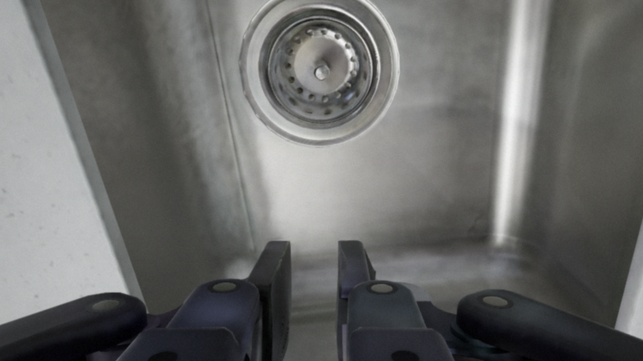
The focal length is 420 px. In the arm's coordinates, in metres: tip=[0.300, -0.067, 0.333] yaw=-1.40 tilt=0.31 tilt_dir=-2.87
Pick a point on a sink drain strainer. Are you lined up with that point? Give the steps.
Sink drain strainer: pixel (319, 69)
Going straight down, the gripper lands at: (318, 87)
Offset right in the picture ~ 0.001 m
Offset up in the picture ~ 0.018 m
Picture right, in the arm's axes = (cos(yaw), sin(yaw)) = (cos(-1.40), sin(-1.40)) = (0.170, -0.985)
Picture up, in the arm's axes = (-sin(yaw), cos(yaw)) = (0.985, 0.170)
Move = offset right * picture right + offset up * picture up = 0.001 * (0.170, -0.985) + 0.018 * (0.985, 0.170) = (0.018, 0.002) m
Goal = tip + move = (0.300, -0.067) + (0.018, 0.002) = (0.318, -0.065) m
Length of the move = sqrt(0.018**2 + 0.002**2) = 0.018 m
Lined up (within 0.02 m)? 0.018 < 0.02, so yes
